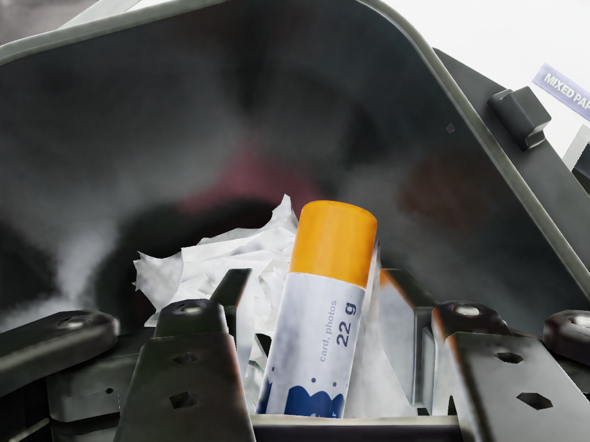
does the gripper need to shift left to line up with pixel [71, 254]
yes
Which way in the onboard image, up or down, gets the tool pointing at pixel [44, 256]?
It's up.
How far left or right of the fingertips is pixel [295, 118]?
Roughly 6 millimetres to the left.
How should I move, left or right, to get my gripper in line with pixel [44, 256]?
Left.
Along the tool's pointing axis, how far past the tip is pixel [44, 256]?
Around 12 millimetres forward.
